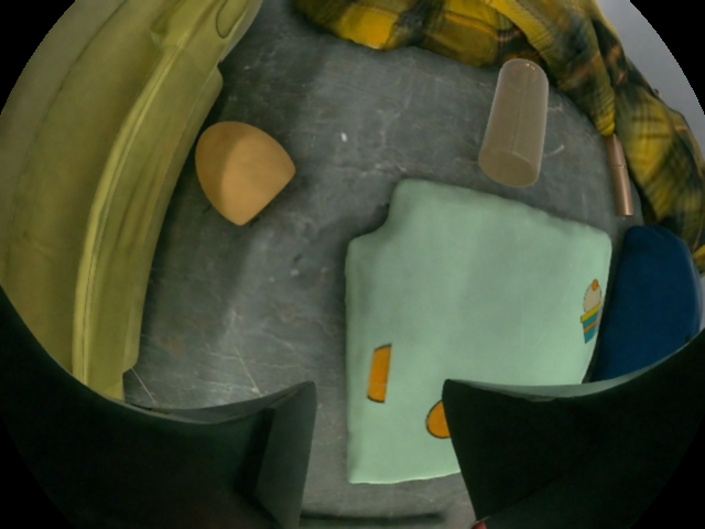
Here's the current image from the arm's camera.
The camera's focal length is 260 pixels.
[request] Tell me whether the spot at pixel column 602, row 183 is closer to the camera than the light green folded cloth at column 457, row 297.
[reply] No
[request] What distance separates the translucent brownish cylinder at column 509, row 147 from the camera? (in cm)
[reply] 10.5cm
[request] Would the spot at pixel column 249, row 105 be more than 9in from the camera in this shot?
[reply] No
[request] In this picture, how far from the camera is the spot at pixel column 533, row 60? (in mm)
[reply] 113mm
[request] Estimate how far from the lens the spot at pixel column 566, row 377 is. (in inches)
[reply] 5.6in
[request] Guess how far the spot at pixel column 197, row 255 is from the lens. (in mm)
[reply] 123mm
